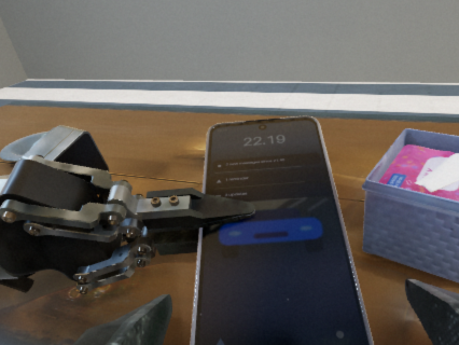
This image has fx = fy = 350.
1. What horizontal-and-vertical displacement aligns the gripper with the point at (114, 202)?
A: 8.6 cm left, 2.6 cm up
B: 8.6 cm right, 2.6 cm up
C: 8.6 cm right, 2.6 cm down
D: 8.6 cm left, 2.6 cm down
A
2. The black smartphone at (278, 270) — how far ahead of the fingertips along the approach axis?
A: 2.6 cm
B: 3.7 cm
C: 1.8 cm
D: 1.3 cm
B
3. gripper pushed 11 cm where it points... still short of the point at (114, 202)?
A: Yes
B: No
B
